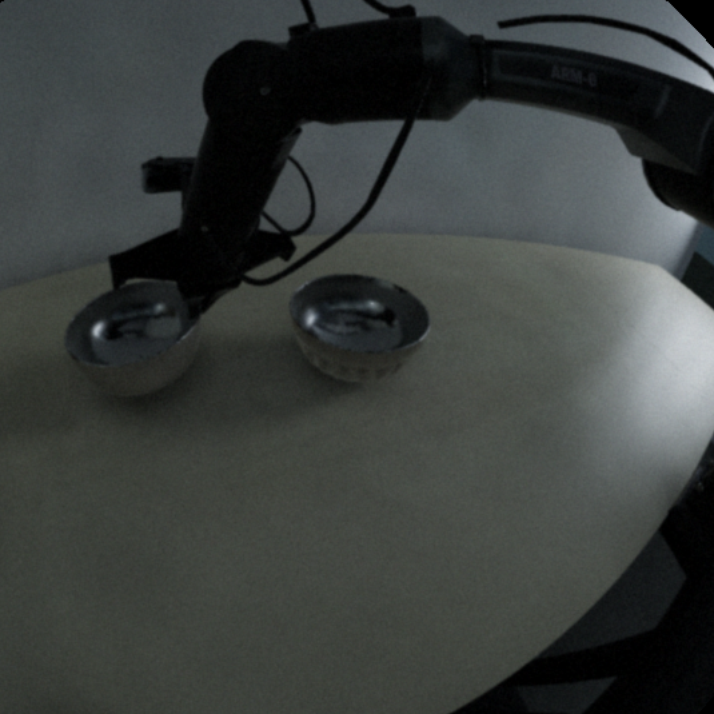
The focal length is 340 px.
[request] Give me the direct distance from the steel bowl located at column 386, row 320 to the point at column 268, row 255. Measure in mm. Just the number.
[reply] 159
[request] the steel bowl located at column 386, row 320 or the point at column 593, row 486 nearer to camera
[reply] point at column 593, row 486
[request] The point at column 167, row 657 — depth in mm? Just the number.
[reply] 129
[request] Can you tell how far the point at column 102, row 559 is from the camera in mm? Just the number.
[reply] 164
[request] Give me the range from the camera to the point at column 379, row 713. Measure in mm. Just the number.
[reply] 125
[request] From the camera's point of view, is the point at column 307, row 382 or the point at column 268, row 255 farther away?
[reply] point at column 307, row 382
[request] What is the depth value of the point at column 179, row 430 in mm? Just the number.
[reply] 265
